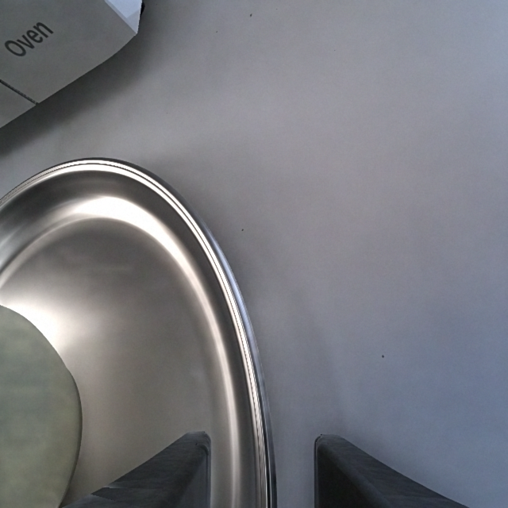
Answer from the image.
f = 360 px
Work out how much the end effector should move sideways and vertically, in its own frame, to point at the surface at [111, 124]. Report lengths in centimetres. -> 8.1 centimetres left and 13.1 centimetres up.
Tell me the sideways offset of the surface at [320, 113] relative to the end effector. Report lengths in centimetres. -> 2.2 centimetres right.
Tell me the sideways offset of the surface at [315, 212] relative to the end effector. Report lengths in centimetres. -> 1.8 centimetres right.
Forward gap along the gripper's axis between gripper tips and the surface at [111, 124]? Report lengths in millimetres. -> Approximately 110 millimetres.
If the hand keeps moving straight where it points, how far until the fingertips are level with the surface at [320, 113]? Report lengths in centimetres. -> Approximately 4.0 centimetres.
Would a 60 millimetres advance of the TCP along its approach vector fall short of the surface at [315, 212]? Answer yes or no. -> No.
